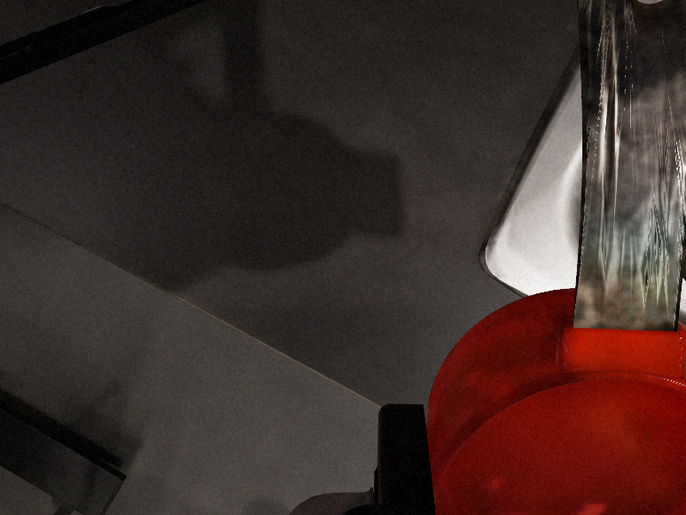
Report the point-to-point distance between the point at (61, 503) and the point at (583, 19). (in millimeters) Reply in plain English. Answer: The distance is about 1236 mm.
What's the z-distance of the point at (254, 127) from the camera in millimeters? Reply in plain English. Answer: It's 348 mm away.
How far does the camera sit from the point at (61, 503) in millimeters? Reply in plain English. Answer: The depth is 1239 mm.
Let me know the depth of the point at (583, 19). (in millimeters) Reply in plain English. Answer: I'd say 116 mm.
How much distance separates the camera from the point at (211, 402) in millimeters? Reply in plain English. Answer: The point at (211, 402) sits about 1228 mm away.
